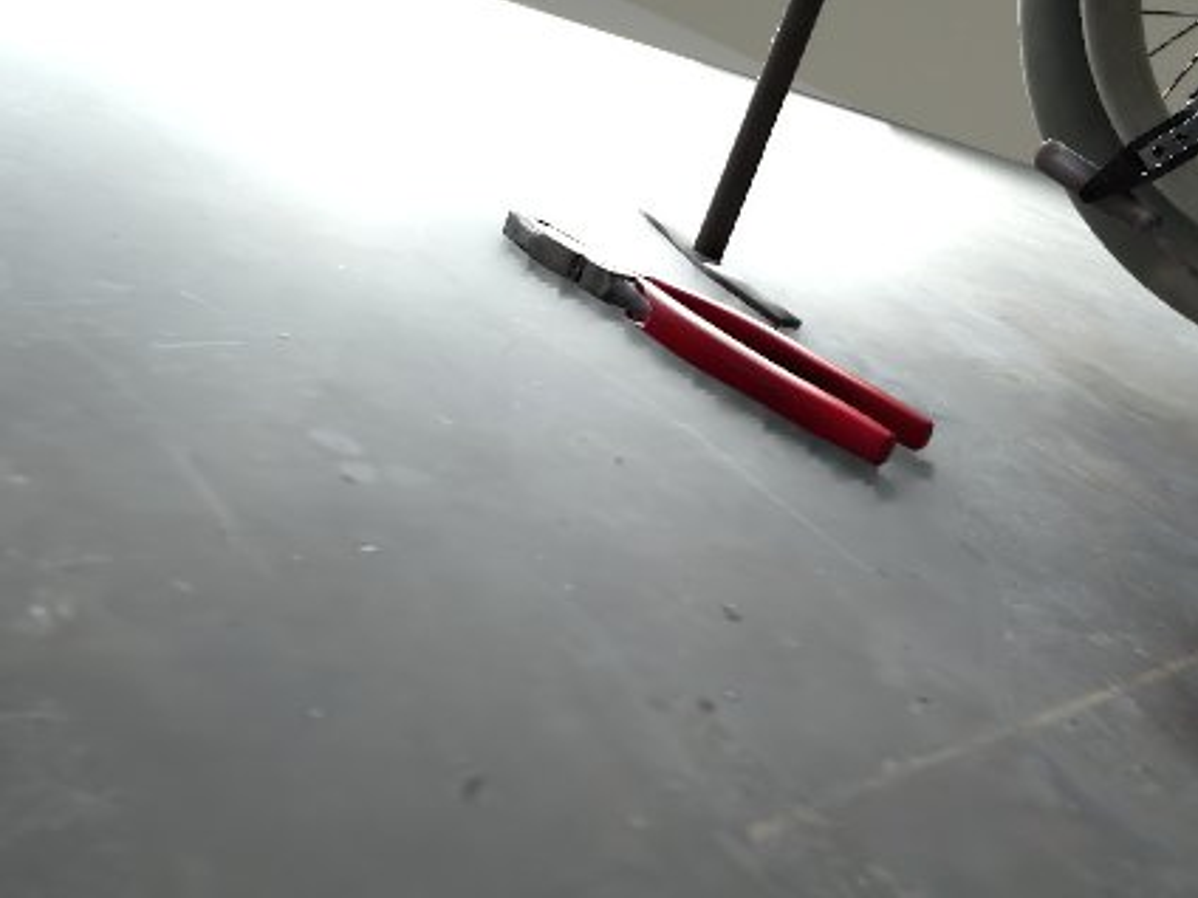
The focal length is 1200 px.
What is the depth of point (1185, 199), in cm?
78.8
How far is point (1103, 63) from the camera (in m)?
0.827
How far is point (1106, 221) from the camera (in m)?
0.820
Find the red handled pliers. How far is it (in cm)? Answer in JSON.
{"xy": [752, 360], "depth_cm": 50.0}
